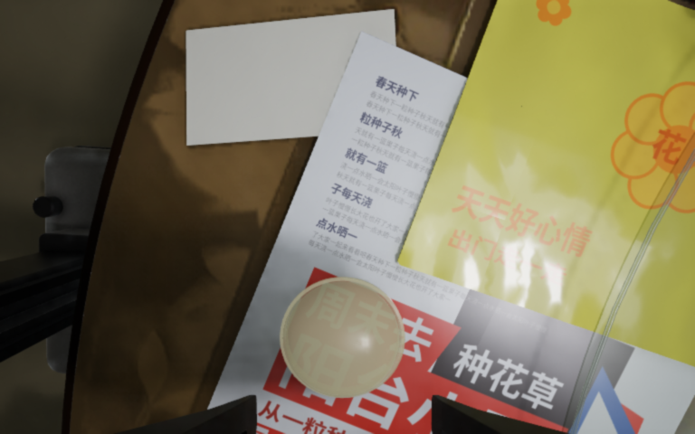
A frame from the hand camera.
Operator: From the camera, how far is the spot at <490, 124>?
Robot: 17.5 cm
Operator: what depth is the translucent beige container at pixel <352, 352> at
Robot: 16.6 cm
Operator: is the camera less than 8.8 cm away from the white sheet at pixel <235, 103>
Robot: No
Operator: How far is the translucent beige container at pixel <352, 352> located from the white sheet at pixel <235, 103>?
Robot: 12.0 cm
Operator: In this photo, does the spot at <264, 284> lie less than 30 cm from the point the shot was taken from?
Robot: Yes
